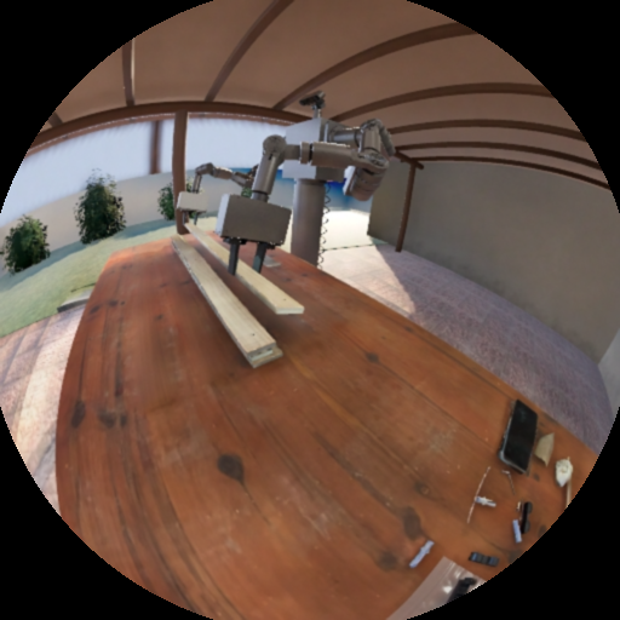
Operator: So how far away from us is the smartphone near (523, 426) in this picture?
A: 0.752 m B: 0.219 m C: 0.499 m D: 0.331 m
Robot: B: 0.219 m
Operator: Tell me if the spot at pixel (333, 81) is beyond 3 m from the camera.
A: Yes B: No
Robot: B: No
Operator: the camera and the pine plank near (229, 303) less than 0.2 m apart?
A: Yes B: No
Robot: B: No
